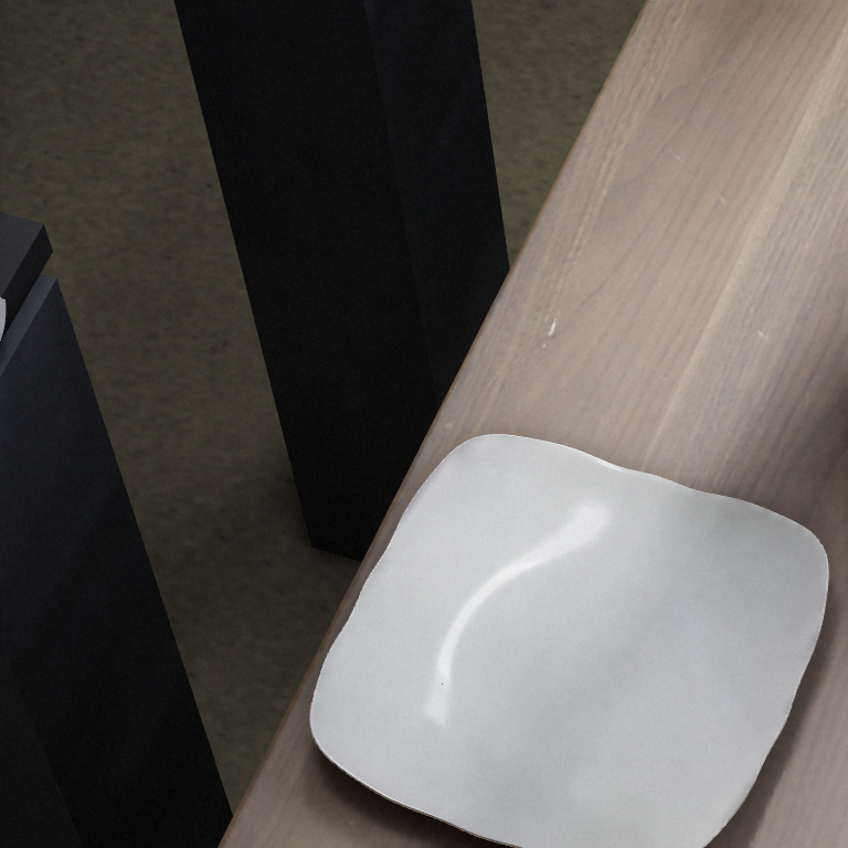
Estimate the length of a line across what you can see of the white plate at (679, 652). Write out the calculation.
Real size ≈ 21.4 cm
Opposite edges: (370, 575), (779, 733)
Size in the image = sqrt((779 - 370)^2 + (733 - 575)^2) = 438 px
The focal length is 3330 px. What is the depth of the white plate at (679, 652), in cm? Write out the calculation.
Distance from the camera = focal length * real size / size in the image = 3330 * 21.4 / 438 = 162.7 cm
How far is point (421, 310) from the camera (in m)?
2.327
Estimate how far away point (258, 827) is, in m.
1.545
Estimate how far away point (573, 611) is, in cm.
158.8
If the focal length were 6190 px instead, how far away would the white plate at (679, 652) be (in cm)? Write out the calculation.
Distance from the camera = focal length * real size / size in the image = 6190 * 21.4 / 438 = 302.4 cm
